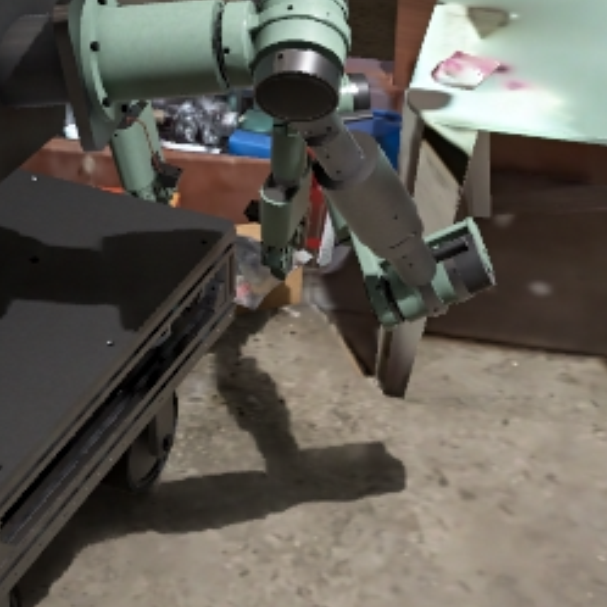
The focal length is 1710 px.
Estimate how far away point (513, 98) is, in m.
2.18
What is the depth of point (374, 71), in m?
2.92
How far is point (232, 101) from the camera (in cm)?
277.2
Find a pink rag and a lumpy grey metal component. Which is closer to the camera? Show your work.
Pink rag: pixel (474, 71), depth ≈ 217.9 cm
Lumpy grey metal component: pixel (205, 127), depth ≈ 271.1 cm
Compare the depths: 217.9 < 271.1
Answer: pink rag
